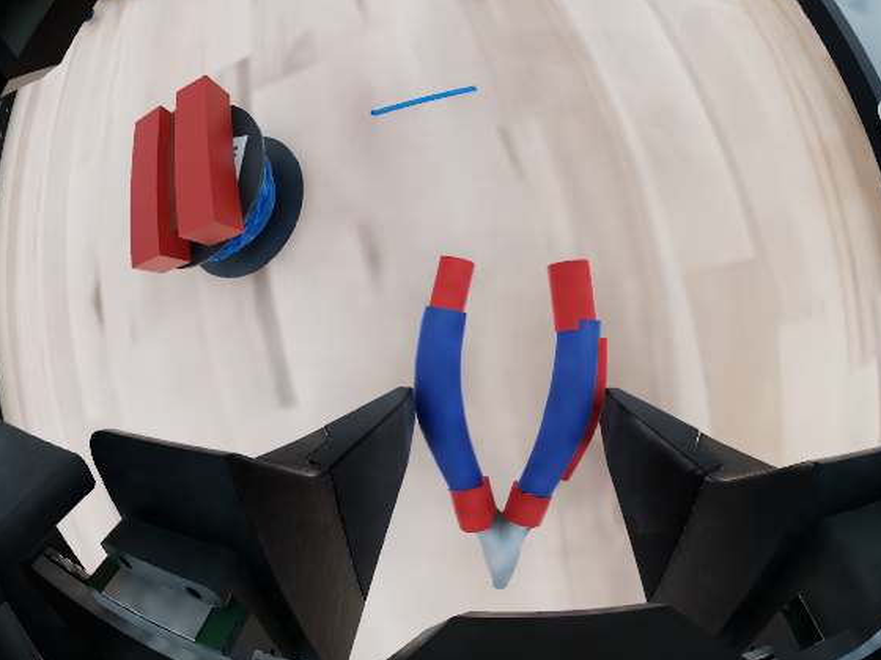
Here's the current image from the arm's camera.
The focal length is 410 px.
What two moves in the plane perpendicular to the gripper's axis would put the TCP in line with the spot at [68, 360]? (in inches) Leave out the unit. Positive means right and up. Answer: [-11.0, -0.7]
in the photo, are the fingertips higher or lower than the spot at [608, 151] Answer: lower
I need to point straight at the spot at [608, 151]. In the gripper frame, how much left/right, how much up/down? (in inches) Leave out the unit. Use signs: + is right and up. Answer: [1.7, 3.1]
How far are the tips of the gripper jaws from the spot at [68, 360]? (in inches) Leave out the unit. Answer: 11.2
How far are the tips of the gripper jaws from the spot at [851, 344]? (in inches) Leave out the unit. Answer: 7.8
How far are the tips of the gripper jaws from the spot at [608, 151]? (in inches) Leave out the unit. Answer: 4.7
